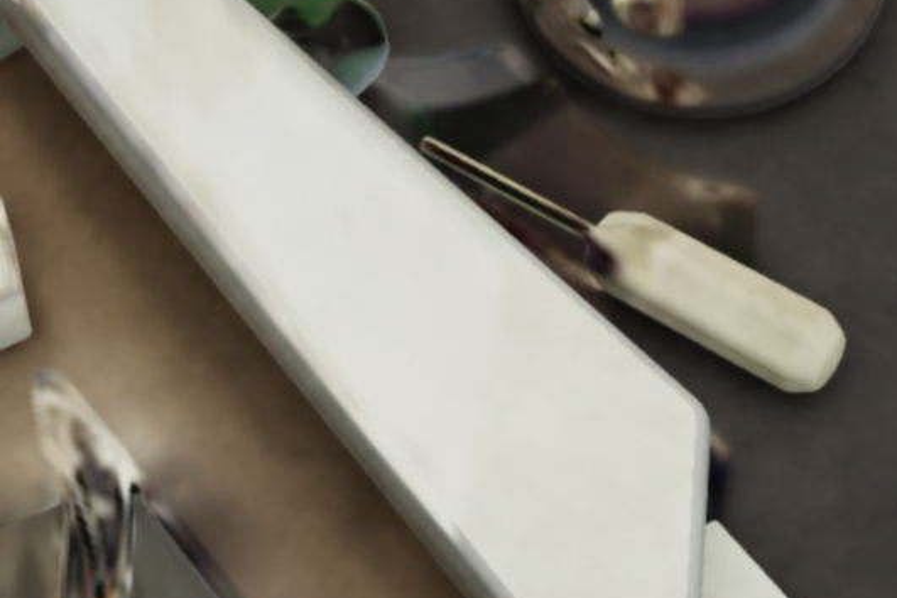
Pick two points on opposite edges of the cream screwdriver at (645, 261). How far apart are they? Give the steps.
Physical span: about 14.5 cm
Edge pixels: (422, 138), (836, 367)
Apparent span = sqrt((836 - 422)^2 + (367 - 138)^2) = 473 px
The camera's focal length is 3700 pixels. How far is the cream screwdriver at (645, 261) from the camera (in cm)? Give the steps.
Depth = focal length * physical span / apparent span = 3700 * 14.5 / 473 = 113.4 cm
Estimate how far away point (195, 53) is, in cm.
106.4
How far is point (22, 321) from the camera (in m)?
1.076
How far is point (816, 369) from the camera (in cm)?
106.0
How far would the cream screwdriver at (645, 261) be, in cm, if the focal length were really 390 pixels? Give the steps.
Depth = focal length * physical span / apparent span = 390 * 14.5 / 473 = 12.0 cm
